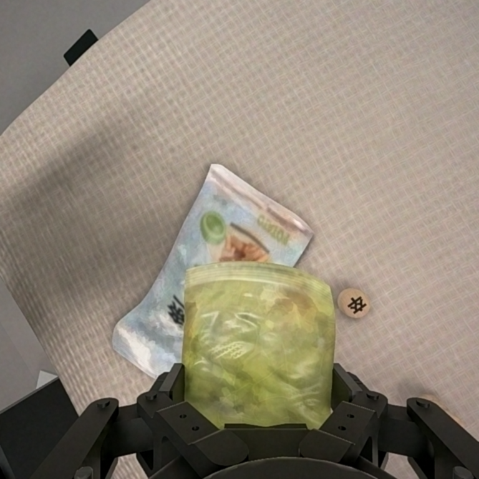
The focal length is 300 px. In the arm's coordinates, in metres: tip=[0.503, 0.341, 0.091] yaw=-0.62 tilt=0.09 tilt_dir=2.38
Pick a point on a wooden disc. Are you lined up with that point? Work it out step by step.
Wooden disc: pixel (355, 309)
Where the gripper would land: (259, 330)
Error right in the picture ≈ 0.082 m
Error up in the picture ≈ 0.026 m
Picture right, in the arm's axes = (cos(yaw), sin(yaw)) = (cos(-0.62), sin(-0.62)) = (0.814, -0.581)
Picture up, in the arm's axes = (-sin(yaw), cos(yaw)) = (0.581, 0.814)
Move = error right * picture right + error up * picture up = 0.082 * (0.814, -0.581) + 0.026 * (0.581, 0.814) = (0.082, -0.026) m
Target = tip + move = (0.503, 0.341) + (0.082, -0.026) = (0.585, 0.315) m
Length of the move = sqrt(0.082^2 + (-0.026)^2) = 0.086 m
Lined up (within 0.02 m)? 0.086 >= 0.02, so no
